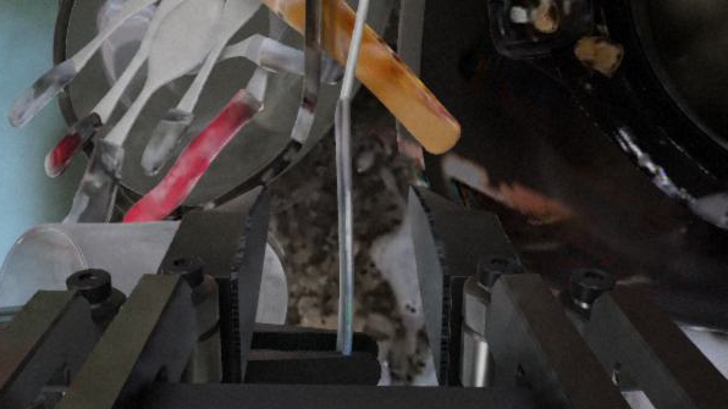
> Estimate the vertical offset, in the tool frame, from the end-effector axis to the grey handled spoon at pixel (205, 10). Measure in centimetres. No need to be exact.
Up by 1 centimetre
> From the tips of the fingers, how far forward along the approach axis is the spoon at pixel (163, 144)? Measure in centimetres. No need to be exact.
About 21 centimetres
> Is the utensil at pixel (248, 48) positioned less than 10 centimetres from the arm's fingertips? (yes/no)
No
